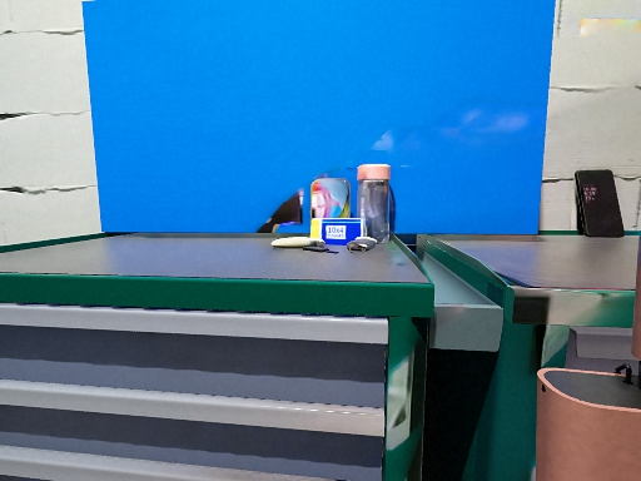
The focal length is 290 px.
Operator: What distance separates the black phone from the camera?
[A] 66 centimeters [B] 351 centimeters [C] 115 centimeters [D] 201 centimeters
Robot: [A]
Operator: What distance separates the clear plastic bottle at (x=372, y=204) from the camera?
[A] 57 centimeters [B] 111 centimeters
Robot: [A]
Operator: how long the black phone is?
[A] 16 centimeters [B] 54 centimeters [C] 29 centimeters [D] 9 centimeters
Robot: [A]
